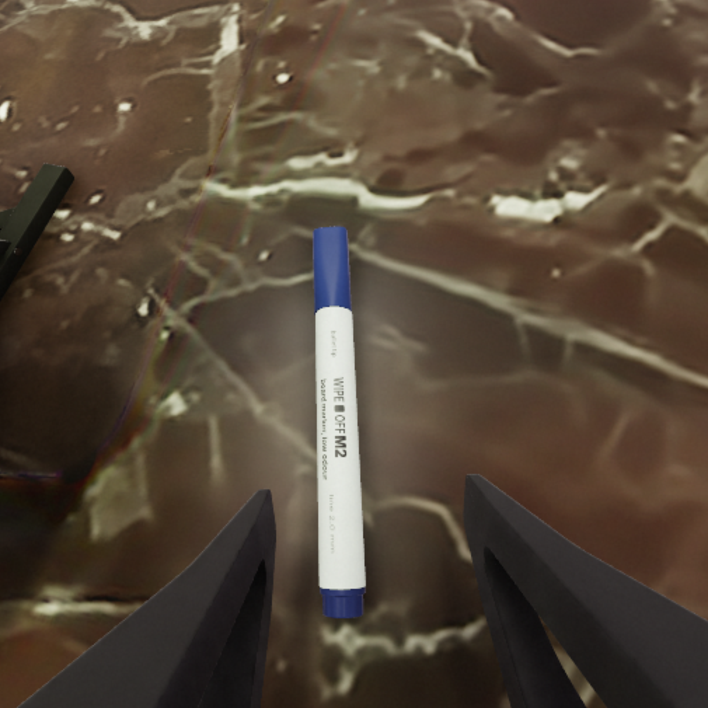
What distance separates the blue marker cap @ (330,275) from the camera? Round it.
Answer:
19 cm
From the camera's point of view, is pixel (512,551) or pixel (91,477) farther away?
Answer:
pixel (91,477)
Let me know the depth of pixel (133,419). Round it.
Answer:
18 cm
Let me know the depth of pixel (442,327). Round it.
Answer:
20 cm
